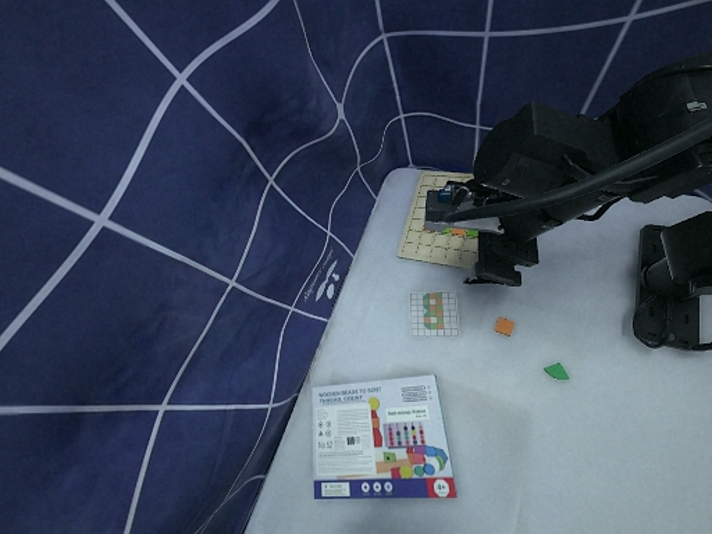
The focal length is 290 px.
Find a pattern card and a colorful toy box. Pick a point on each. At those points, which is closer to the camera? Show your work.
Pattern card: at (430, 320), depth ≈ 54.4 cm
Colorful toy box: at (398, 415), depth ≈ 47.0 cm
Compare the depths: 47.0 < 54.4
Closer to the camera: colorful toy box
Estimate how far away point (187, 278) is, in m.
0.29
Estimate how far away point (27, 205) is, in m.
0.18
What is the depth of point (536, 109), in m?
0.23
